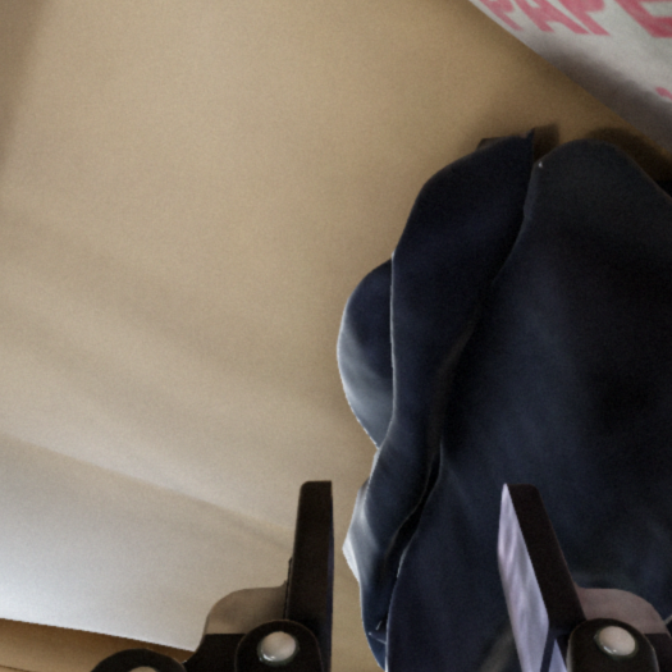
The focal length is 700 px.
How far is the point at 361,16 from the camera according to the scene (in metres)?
0.20

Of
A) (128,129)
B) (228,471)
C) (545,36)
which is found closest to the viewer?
(545,36)

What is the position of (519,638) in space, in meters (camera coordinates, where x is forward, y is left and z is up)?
(0.122, -0.033, -0.055)

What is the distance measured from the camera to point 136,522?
0.941 ft

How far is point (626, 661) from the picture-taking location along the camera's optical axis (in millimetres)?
91

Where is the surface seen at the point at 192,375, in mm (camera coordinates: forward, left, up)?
(252, 51, -15)

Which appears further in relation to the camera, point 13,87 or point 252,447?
point 252,447

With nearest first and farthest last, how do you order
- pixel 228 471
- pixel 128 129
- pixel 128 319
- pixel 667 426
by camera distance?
pixel 667 426 < pixel 128 129 < pixel 128 319 < pixel 228 471

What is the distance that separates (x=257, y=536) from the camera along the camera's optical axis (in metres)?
0.28

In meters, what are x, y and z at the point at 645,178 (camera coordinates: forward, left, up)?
(0.173, -0.076, 0.038)

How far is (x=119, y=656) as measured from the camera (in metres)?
0.10

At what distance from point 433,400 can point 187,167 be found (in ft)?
0.36

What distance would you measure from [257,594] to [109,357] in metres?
0.16

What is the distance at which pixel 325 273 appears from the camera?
0.23 metres

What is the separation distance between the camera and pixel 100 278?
0.798 ft

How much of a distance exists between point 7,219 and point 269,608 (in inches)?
7.24

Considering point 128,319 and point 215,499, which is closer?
point 128,319

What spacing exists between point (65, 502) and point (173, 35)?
183 mm

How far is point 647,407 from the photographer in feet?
0.48

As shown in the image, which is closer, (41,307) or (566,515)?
(566,515)

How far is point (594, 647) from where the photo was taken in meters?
0.09

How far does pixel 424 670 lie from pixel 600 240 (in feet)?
0.38

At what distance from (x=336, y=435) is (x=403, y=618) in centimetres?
7.9
